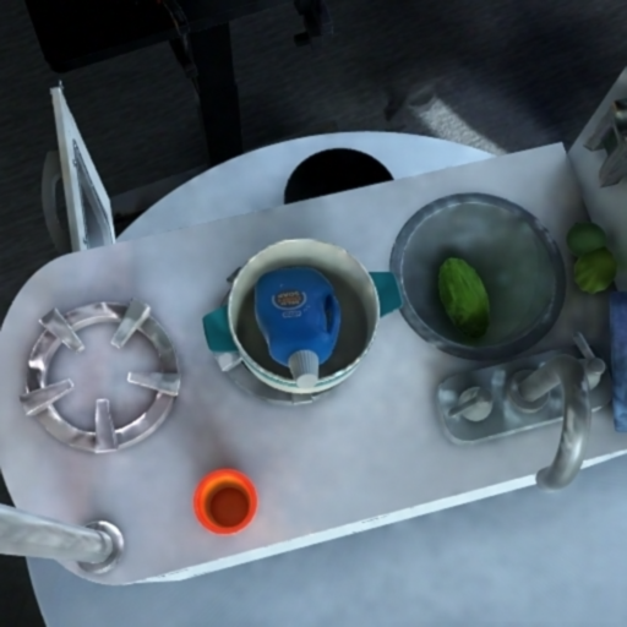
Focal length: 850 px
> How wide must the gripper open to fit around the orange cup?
Probably around 5.0 centimeters.
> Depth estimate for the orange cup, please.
I'd say 73.0 centimeters.
